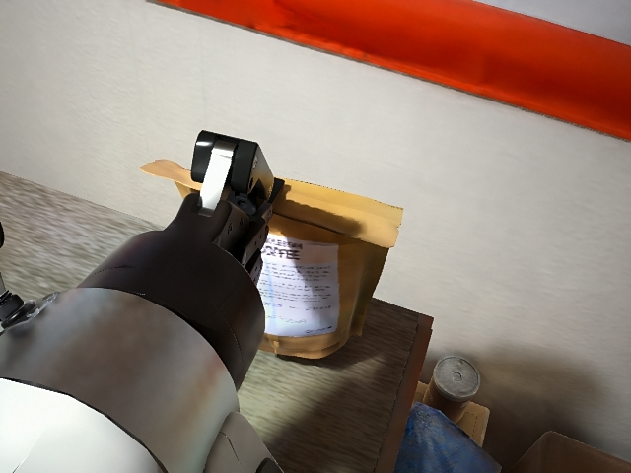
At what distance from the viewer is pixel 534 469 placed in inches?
44.78

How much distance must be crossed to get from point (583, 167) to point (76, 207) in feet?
2.068

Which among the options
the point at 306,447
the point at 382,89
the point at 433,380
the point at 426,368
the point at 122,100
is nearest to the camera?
the point at 306,447

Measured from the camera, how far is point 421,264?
106.2 centimetres

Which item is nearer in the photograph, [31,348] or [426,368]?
[31,348]

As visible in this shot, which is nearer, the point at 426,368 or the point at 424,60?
the point at 424,60

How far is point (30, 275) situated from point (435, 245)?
2.087ft

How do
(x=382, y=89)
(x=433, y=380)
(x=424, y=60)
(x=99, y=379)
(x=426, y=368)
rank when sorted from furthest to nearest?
(x=426, y=368) > (x=433, y=380) > (x=382, y=89) > (x=424, y=60) > (x=99, y=379)

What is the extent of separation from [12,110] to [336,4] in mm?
775

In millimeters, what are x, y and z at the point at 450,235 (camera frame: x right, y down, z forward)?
(216, -2, 990)

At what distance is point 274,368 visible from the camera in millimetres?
548

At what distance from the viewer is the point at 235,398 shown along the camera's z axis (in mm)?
208

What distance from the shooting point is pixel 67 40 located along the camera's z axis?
3.402ft

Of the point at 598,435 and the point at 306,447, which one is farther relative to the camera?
the point at 598,435

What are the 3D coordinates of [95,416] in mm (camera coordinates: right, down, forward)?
(-57, 46, 158)

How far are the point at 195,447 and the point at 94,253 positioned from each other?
47.7 cm

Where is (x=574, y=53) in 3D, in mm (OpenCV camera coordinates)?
(294, -208, 702)

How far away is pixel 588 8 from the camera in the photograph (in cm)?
66.0

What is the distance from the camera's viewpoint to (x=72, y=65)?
3.520 ft

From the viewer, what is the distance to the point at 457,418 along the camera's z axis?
47.15 inches

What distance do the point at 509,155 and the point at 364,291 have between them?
1.508 feet

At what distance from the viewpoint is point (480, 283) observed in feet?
3.397

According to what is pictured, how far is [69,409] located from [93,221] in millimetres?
520
